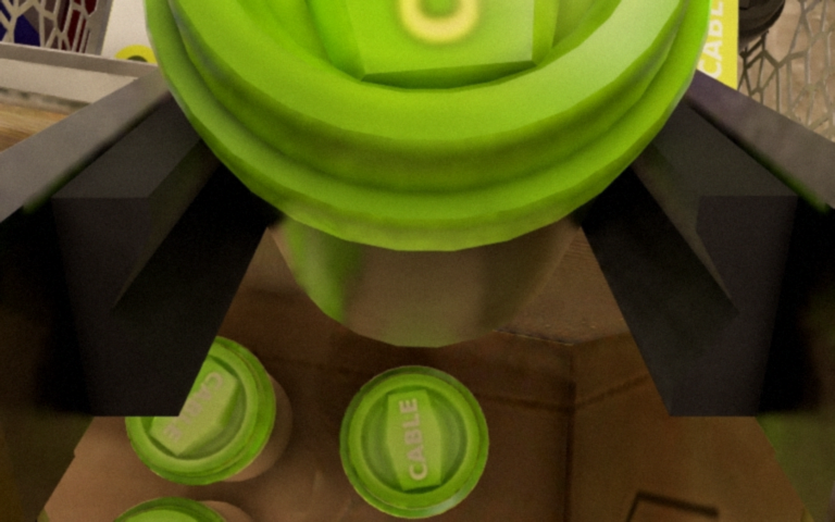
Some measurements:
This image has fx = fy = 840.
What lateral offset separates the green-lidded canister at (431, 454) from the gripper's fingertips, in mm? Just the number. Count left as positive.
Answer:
-3
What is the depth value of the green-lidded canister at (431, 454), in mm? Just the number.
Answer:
281
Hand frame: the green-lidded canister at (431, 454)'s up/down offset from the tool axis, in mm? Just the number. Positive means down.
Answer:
140
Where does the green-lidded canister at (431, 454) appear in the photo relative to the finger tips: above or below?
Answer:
below
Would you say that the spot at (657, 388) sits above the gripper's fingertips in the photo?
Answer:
no
